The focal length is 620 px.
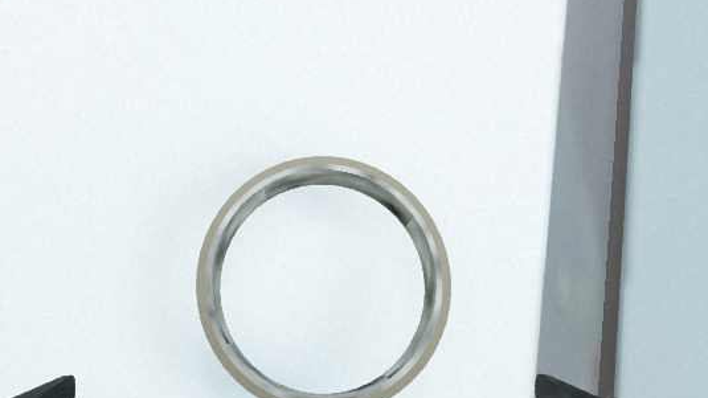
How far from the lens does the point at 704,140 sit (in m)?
0.254

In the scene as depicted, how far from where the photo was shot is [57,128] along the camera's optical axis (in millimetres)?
236

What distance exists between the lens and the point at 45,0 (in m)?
0.247

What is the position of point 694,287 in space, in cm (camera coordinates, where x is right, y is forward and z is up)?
(12.2, 24.2, -3.1)

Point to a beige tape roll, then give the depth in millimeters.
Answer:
[433, 282], 216 millimeters

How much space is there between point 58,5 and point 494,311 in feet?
0.703

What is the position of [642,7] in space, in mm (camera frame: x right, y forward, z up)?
(120, 266, 83)

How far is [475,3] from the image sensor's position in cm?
26.1

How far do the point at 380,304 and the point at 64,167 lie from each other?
13.2cm

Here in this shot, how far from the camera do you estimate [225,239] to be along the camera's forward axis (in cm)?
22.0

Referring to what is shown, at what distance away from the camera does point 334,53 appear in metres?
0.251

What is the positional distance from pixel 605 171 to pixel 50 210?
23.4 centimetres

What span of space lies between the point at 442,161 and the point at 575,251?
9.8cm

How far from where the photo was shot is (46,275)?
224 millimetres

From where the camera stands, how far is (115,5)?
9.79 inches
